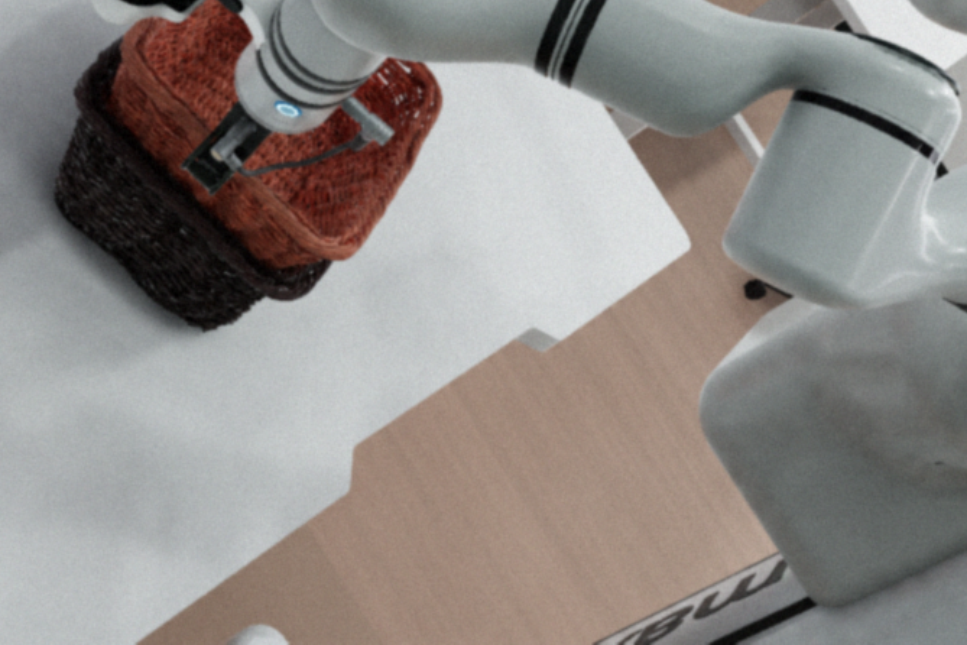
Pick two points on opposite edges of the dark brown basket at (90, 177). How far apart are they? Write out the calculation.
True span ≈ 17.2 cm
Edges: (78, 109), (255, 300)
Span in the image = √((255 - 78)² + (300 - 109)²) = 260 px
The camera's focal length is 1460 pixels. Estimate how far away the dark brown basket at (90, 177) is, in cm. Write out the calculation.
Distance from the camera = focal length × true span / span in the image = 1460 × 17.2 / 260 = 96.6 cm
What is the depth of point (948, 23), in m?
1.264
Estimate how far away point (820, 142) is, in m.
0.588
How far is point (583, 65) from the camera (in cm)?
60.6
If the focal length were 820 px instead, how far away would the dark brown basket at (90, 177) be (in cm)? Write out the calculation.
Distance from the camera = focal length × true span / span in the image = 820 × 17.2 / 260 = 54.2 cm
